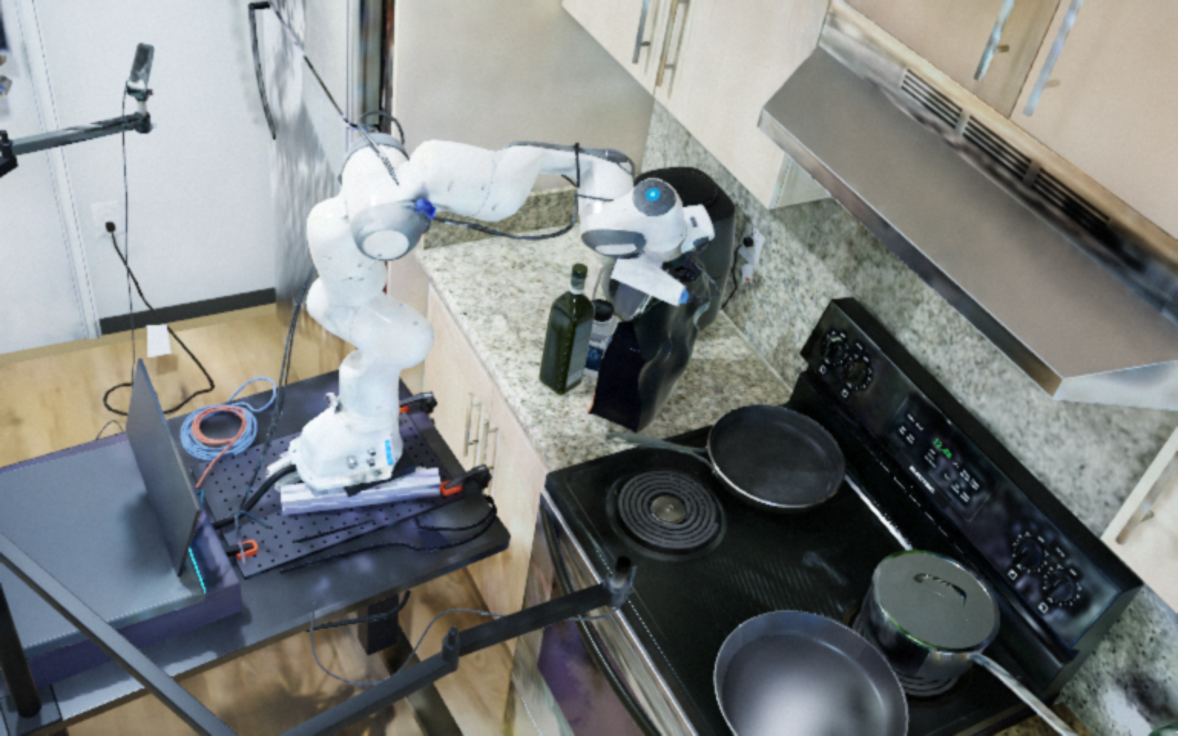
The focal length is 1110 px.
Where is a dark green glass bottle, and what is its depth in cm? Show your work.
Pixel: (571, 359)
Opposite edges: (546, 330), (590, 339)
Span in pixels = sqrt((590 - 546)^2 + (339 - 330)^2) = 45 px
True span ≈ 9.3 cm
Depth = focal length * true span / span in pixels = 1110 * 9.3 / 45 = 229.4 cm
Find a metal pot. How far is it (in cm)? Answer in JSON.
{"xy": [891, 640], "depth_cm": 186.0}
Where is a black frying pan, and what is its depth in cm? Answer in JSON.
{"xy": [798, 473], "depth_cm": 220.4}
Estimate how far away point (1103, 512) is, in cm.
180.3
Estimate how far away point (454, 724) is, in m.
2.615
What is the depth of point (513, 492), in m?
2.567
